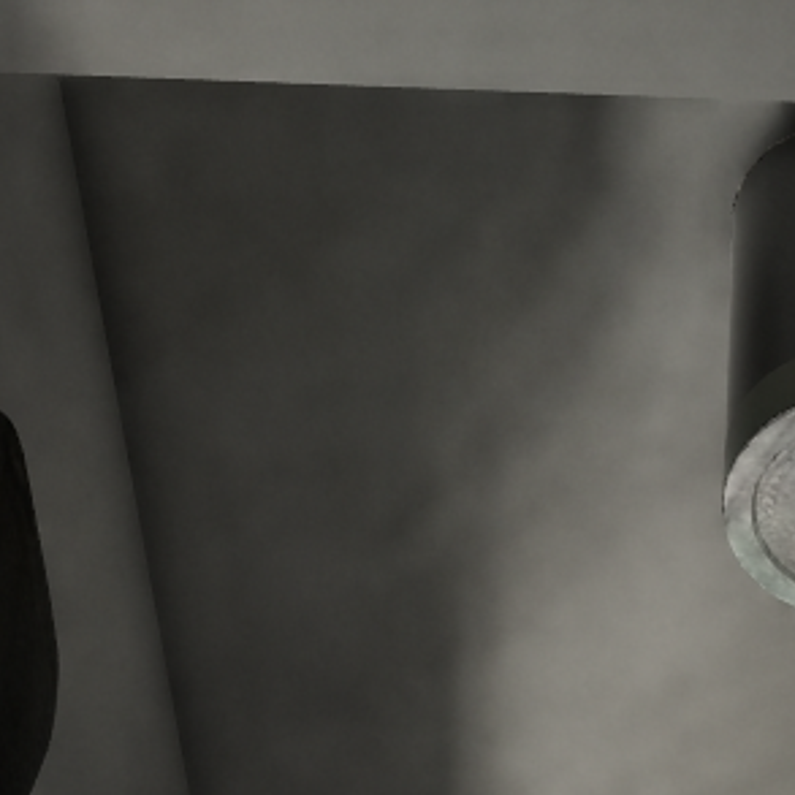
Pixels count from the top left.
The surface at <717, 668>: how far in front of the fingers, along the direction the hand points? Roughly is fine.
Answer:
21 cm.
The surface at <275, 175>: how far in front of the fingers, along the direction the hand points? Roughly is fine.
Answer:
21 cm.
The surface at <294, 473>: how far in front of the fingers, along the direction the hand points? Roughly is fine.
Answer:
22 cm.
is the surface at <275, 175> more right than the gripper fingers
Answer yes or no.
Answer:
No.
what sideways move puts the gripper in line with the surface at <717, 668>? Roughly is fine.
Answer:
Right 4 cm.
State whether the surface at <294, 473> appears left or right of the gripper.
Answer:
Left.
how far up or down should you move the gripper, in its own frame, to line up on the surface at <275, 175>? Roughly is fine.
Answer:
Down 6 cm.
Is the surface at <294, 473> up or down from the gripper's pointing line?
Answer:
Down.
